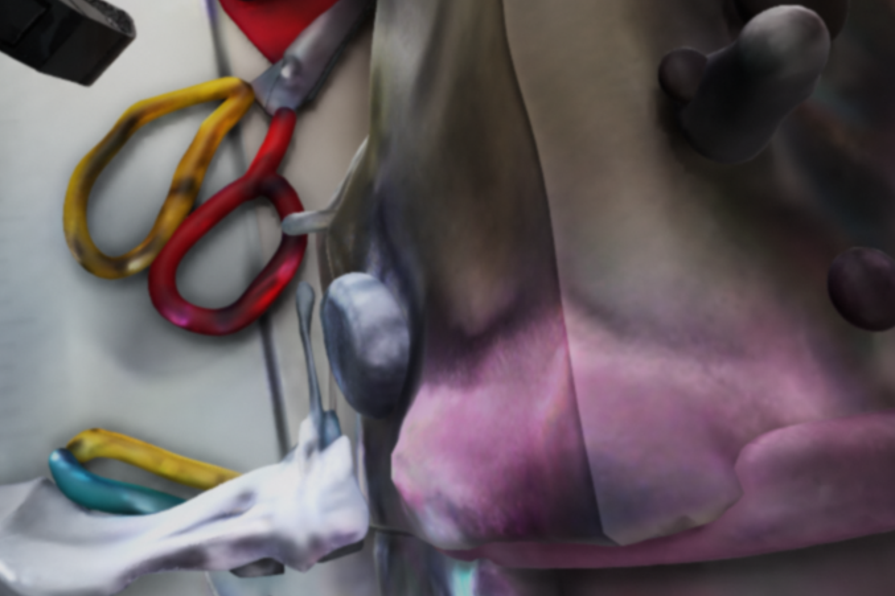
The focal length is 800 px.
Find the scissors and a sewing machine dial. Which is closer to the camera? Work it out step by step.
Scissors: at (168, 246), depth ≈ 38.2 cm
Sewing machine dial: at (353, 304), depth ≈ 26.6 cm
Depths: 26.6 < 38.2
Closer to the camera: sewing machine dial
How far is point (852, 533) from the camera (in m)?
0.158
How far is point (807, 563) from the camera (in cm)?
17.4
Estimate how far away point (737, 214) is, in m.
0.181
